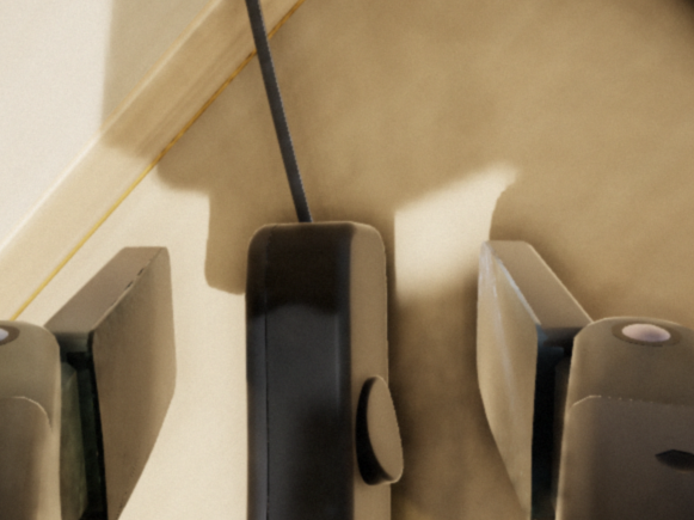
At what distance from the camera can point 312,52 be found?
13.6cm

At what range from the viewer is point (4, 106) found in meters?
0.135

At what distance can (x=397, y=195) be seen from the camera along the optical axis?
0.426ft

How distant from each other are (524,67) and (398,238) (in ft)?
0.104

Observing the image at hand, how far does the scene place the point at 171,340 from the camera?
0.385ft

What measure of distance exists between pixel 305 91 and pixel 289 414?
0.053 metres

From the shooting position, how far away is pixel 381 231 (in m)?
0.130

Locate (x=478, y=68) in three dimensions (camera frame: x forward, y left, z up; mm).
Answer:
(126, -20, 29)

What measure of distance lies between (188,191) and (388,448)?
5.6 centimetres

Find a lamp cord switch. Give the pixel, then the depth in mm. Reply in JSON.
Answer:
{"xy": [305, 410], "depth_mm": 112}

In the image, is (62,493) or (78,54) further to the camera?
(78,54)

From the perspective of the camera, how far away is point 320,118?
0.135 m

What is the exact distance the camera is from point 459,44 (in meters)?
0.127

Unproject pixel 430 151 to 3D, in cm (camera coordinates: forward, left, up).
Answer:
(12.8, -1.3, 1.7)

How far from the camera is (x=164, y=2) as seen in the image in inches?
4.93

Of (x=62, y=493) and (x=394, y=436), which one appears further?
(x=394, y=436)

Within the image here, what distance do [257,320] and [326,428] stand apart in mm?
17

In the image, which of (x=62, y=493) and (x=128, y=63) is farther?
(x=128, y=63)
